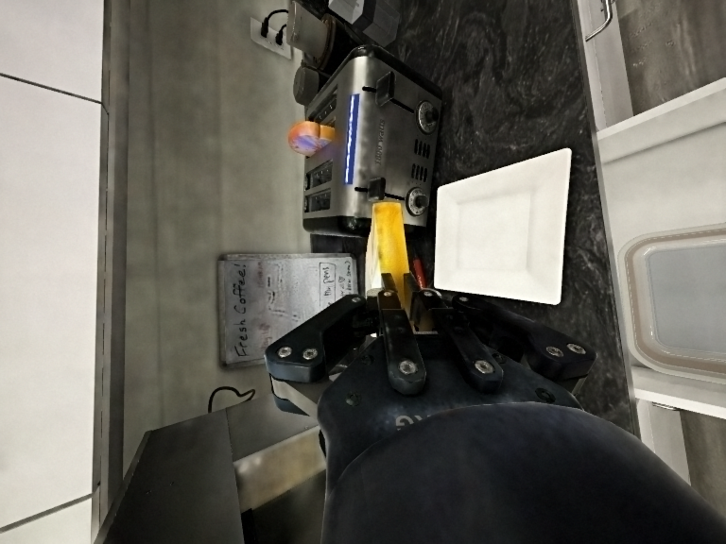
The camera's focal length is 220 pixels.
What depth does the camera see the yellow bread slice at (x=386, y=240) at? Give it in centimetres. -> 16.7 centimeters
What depth does the camera see the surface at (x=366, y=109) at? Give it in centimetres. -> 32.4 centimeters
What depth does the camera see the socket at (x=270, y=43) at? Give it in centimetres. -> 68.1 centimeters
